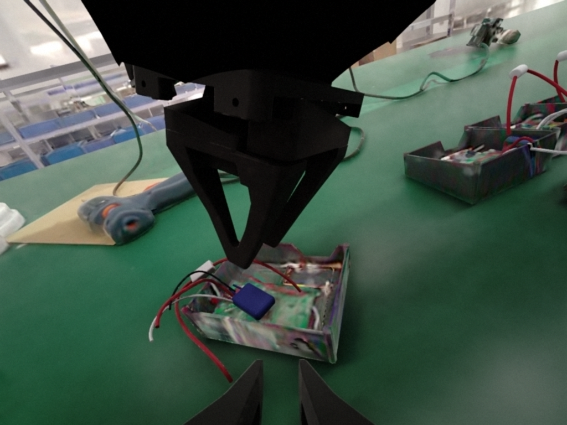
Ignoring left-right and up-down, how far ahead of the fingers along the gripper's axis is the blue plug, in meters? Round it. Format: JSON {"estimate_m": 0.07}
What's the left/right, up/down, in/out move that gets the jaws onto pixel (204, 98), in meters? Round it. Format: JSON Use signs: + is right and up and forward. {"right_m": -0.04, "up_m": 0.12, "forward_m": 0.04}
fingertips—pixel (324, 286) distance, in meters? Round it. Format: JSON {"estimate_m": 0.09}
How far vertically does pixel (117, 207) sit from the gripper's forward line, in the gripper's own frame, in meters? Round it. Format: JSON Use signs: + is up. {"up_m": 0.05}
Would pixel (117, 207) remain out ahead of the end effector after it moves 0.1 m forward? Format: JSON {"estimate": true}
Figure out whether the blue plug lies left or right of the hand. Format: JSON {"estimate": "left"}
